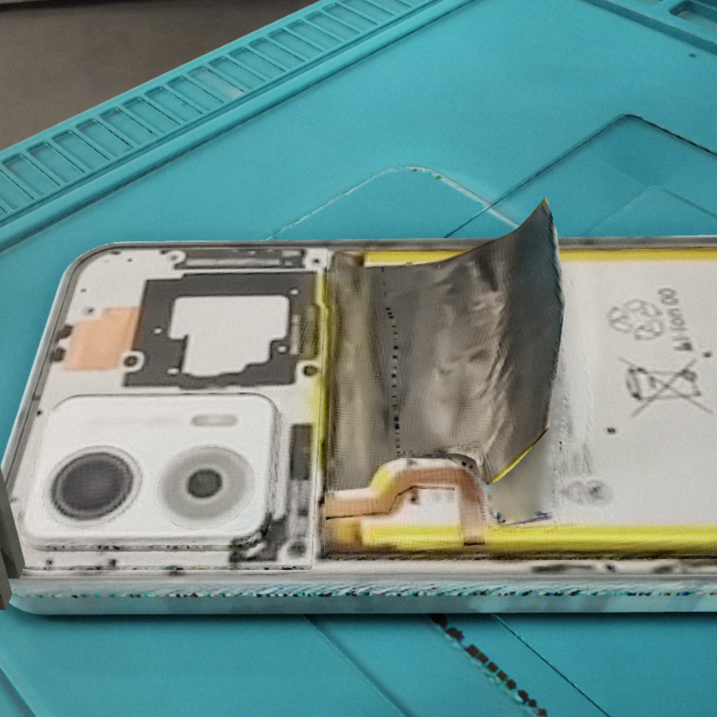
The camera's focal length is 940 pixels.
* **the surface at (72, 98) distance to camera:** 241 mm.
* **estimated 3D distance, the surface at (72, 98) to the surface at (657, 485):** 176 mm.
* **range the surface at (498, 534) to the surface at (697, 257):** 73 mm.
